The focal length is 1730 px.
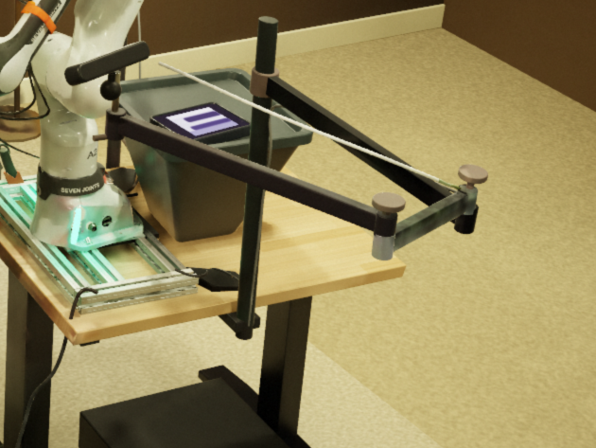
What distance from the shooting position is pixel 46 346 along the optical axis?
11.373 feet

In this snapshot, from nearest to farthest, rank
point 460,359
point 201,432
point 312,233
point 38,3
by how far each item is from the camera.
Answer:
point 38,3 → point 312,233 → point 201,432 → point 460,359

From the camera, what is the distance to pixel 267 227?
3.618m

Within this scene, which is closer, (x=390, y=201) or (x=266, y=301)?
(x=390, y=201)

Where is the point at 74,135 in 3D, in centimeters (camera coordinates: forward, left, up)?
(328.6, 42.5, 16.7)

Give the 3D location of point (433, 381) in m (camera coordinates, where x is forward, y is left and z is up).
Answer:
(4.502, -0.353, -0.409)

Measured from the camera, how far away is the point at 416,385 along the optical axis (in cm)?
447.2

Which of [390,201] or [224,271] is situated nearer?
[390,201]

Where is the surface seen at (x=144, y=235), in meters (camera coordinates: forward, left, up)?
(3.448, 0.306, -0.023)

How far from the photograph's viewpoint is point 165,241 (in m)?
3.516

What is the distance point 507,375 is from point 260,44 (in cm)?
177.8

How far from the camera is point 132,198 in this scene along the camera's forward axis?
12.048 feet

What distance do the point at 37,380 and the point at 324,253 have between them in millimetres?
635

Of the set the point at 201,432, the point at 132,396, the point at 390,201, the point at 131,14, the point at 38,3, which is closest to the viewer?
the point at 390,201

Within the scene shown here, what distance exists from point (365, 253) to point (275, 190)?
1.002 metres

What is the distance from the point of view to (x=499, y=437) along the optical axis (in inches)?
169.63

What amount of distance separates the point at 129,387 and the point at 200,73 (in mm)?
1004

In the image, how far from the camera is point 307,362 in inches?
177.48

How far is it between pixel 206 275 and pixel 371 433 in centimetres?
103.6

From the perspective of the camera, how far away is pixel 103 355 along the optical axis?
4.415 metres

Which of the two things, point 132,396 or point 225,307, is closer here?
point 225,307

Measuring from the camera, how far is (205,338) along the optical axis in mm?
4549

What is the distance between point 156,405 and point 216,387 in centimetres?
16.4
